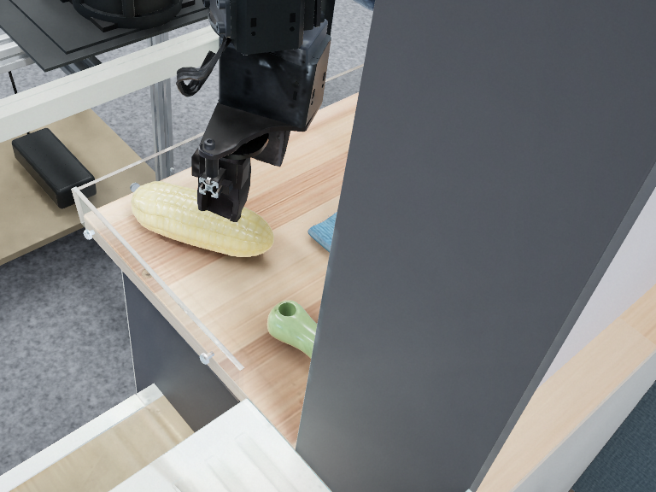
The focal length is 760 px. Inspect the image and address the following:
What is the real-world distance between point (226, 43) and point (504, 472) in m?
0.249

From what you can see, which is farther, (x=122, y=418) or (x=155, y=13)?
(x=155, y=13)

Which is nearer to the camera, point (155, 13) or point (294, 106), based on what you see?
point (294, 106)

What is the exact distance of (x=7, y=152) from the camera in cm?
114.6

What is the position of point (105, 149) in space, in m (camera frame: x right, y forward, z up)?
(-0.346, 1.176, 0.150)

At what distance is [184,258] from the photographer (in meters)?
0.456

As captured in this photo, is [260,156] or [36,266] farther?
[36,266]

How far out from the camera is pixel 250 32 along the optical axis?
316 millimetres

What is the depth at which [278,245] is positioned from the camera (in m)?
0.472

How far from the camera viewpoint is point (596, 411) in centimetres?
43.5

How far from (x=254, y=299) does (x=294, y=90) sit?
0.454 feet

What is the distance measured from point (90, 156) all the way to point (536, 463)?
3.080ft

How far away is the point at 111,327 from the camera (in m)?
1.058

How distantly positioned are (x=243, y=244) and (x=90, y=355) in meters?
0.661

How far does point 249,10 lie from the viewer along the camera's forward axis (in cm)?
30.8

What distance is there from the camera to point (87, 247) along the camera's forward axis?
3.782 ft

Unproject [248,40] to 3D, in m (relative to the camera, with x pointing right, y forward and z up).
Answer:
(-0.033, 0.318, 0.087)
